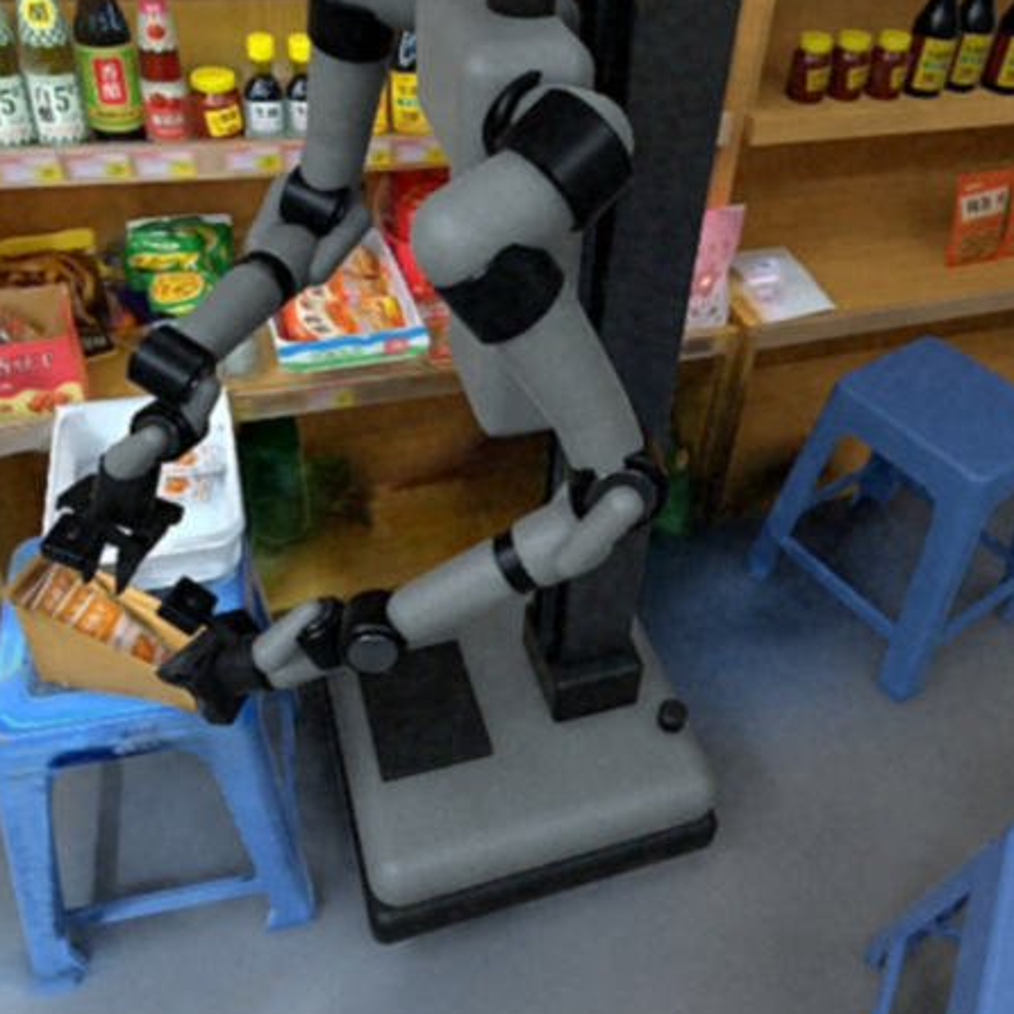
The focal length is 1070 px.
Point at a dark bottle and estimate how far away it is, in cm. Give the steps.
Pixel: (121, 121)
Endpoints: (77, 61), (133, 50)
Span in pixels = sqrt((133 - 77)**2 + (61 - 50)**2) = 57 px
Real span ~ 6.7 cm
Depth = focal length * real span / span in pixels = 1070 * 6.7 / 57 = 125.8 cm
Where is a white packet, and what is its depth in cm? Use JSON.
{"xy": [769, 278], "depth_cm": 188.6}
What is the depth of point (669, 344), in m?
1.136
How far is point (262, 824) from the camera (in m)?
1.284
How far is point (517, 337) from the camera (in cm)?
82.2
